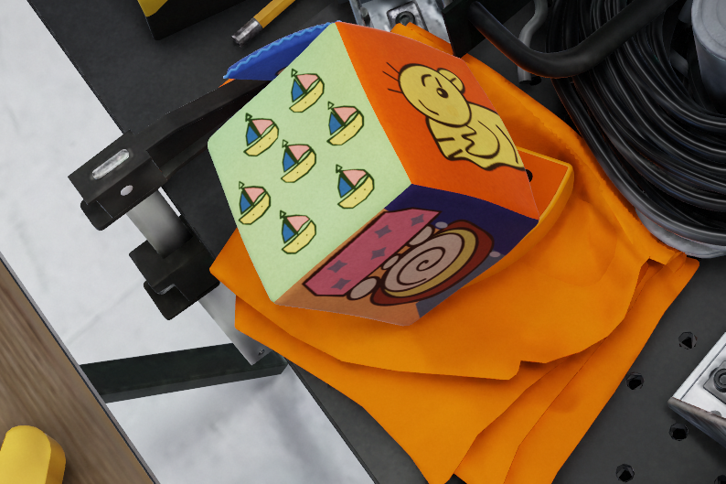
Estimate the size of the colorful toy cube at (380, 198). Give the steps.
Physical span ≈ 11.7 cm
Edges: (301, 30), (432, 308)
Apparent span = √((432 - 301)² + (308 - 30)²) = 307 px
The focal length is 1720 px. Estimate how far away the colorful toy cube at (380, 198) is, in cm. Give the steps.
Distance from the camera = focal length × physical span / apparent span = 1720 × 11.7 / 307 = 65.6 cm
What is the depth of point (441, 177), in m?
0.60
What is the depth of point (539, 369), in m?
0.66
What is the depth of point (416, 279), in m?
0.64
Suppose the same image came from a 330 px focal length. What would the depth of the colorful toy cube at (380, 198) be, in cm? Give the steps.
Distance from the camera = focal length × physical span / apparent span = 330 × 11.7 / 307 = 12.6 cm
